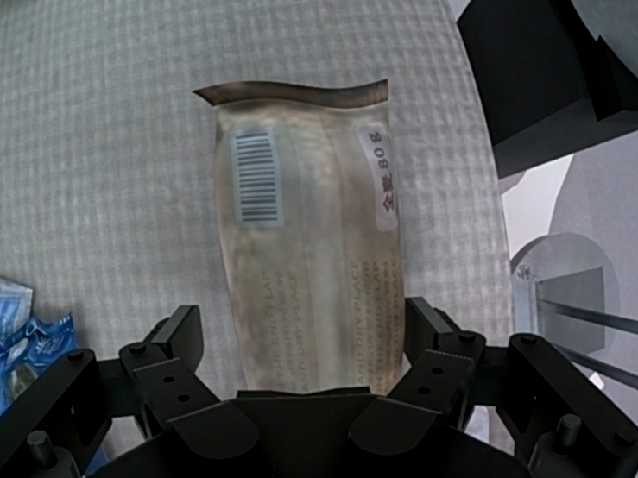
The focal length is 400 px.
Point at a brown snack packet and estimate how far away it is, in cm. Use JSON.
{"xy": [287, 165], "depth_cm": 12.7}
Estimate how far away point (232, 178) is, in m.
0.14
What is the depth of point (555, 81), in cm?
20.5
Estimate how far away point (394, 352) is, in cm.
12.9
